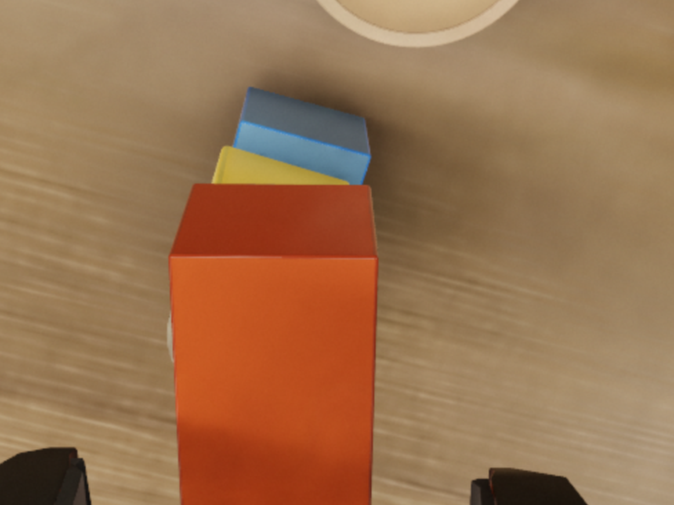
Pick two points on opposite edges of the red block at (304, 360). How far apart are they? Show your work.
Physical span ≈ 2.9 cm
Edges: (174, 360), (375, 360)
Span in the image = 375 − 174 = 201 px
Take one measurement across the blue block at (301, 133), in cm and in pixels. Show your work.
Physical span ≈ 3.0 cm
Edges: (240, 114), (369, 155)
Span in the image = √((369 − 240)² + (155 − 114)²) = 135 px
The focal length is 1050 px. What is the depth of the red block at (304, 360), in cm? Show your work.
Depth = focal length × physical span ÷ span in the image = 1050 × 2.9 ÷ 201 = 15.1 cm
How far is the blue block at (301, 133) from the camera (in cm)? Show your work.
Depth = focal length × physical span ÷ span in the image = 1050 × 3.0 ÷ 135 = 23.3 cm
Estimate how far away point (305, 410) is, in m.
0.154
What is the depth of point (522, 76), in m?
0.255
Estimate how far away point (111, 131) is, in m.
0.259
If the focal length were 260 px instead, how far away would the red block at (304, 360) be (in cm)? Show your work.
Depth = focal length × physical span ÷ span in the image = 260 × 2.9 ÷ 201 = 3.8 cm
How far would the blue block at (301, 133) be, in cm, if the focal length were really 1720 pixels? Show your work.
Depth = focal length × physical span ÷ span in the image = 1720 × 3.0 ÷ 135 = 38.2 cm
